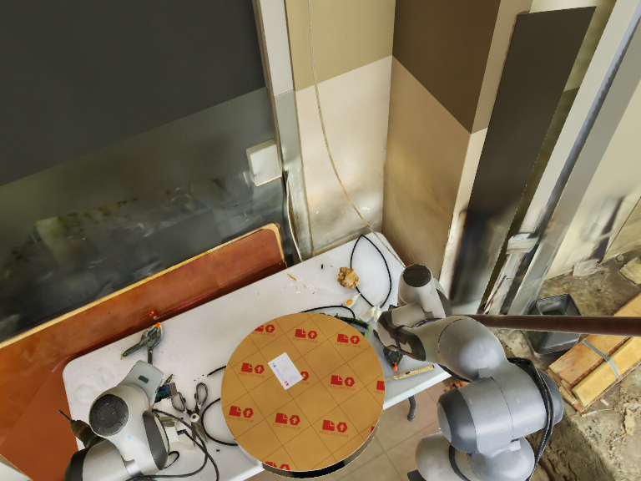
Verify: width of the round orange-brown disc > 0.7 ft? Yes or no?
yes
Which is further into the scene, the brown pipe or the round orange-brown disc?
round orange-brown disc
